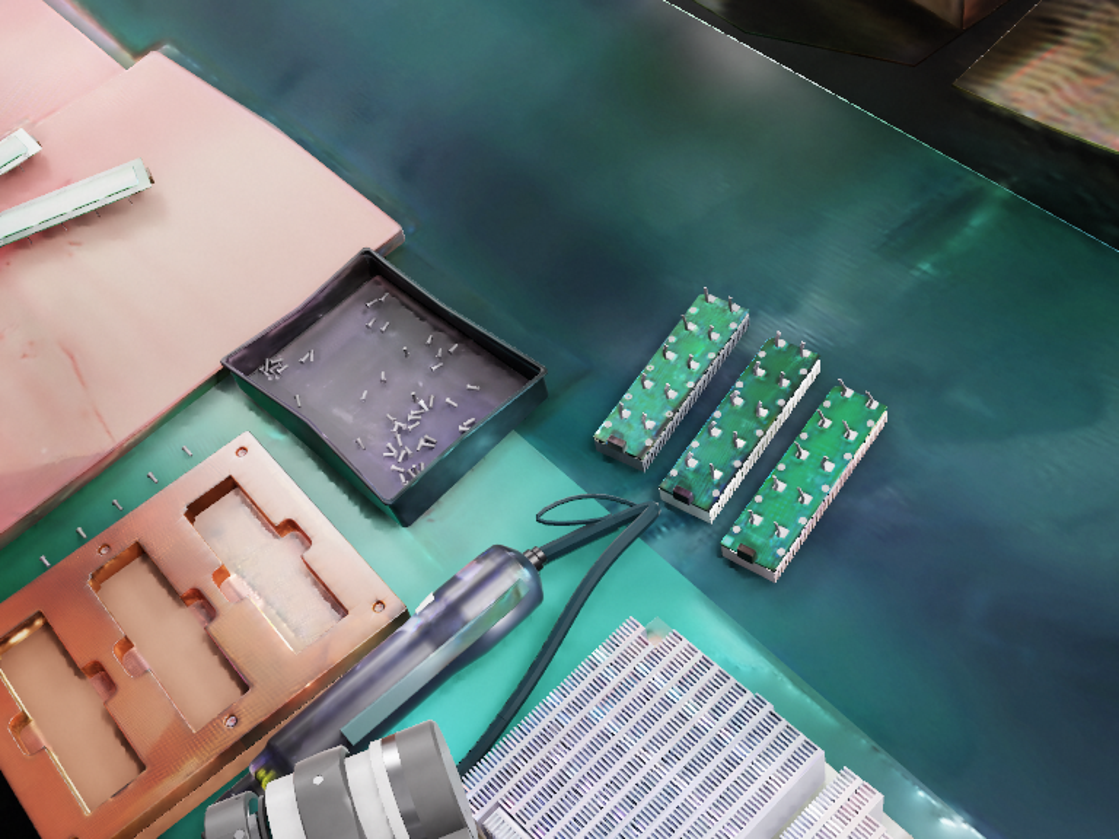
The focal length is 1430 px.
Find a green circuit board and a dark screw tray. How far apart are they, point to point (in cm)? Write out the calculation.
Green circuit board: pixel (679, 375), depth ≈ 111.5 cm
Dark screw tray: pixel (359, 361), depth ≈ 120.0 cm
Offset across the image ≈ 26.3 cm
Depth offset = 120.0 − 111.5 = 8.5 cm
Distance = √(offset across the image² + depth offset²) = √(26.3² + 8.5²) = 27.6 cm
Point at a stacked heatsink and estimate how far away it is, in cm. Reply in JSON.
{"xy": [579, 705], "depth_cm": 93.3}
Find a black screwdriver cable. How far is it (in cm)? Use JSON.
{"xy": [571, 542], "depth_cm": 102.1}
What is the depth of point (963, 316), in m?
1.131
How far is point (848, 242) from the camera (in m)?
1.196
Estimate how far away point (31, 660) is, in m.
1.055
